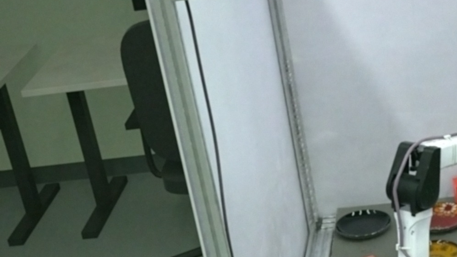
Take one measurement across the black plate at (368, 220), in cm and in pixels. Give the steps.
Physical size ≈ 15.3 cm
Edge pixels: (335, 223), (390, 223)
Apparent size = 390 − 335 = 55 px
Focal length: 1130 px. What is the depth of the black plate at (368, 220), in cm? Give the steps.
Distance = focal length × physical size / apparent size = 1130 × 15.3 / 55 = 314.3 cm
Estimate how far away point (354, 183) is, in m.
3.10
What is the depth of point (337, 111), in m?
3.00
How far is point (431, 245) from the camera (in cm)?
283.0
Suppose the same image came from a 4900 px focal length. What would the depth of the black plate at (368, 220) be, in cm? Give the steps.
Distance = focal length × physical size / apparent size = 4900 × 15.3 / 55 = 1363.1 cm
